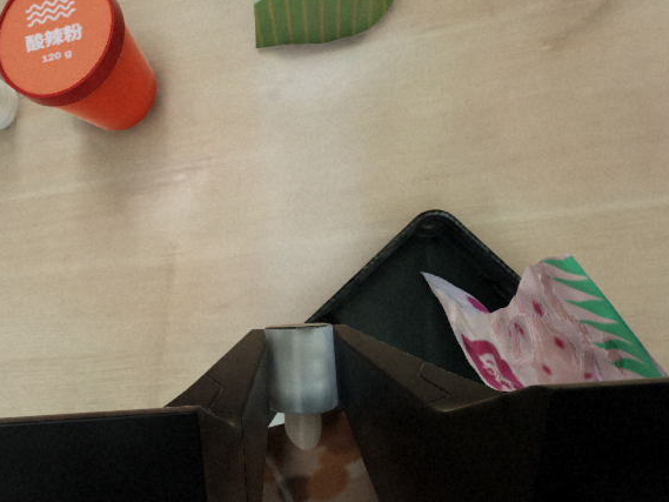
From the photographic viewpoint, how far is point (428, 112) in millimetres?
374

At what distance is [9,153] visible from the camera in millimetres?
376

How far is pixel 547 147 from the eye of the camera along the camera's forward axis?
368mm

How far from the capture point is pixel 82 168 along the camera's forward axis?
37.2cm

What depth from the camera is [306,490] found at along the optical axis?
0.298 feet

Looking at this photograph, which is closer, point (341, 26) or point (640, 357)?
point (640, 357)

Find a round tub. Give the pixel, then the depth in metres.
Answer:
(105, 108), 0.323 metres

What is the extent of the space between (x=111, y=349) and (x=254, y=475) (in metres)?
0.362

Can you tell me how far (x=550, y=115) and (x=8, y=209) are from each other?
558mm

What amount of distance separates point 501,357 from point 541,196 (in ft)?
0.679

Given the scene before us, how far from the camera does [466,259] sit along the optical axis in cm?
35.2

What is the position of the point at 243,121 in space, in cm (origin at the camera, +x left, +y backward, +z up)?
(9.8, -37.6, 13.2)

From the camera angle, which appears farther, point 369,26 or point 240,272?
point 369,26

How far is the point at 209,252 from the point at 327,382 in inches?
11.60

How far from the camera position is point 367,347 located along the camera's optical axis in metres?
0.088

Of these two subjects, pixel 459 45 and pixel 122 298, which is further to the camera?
pixel 459 45

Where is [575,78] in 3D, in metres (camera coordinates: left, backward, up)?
(-0.199, -0.375, 0.149)

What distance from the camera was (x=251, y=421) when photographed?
64mm
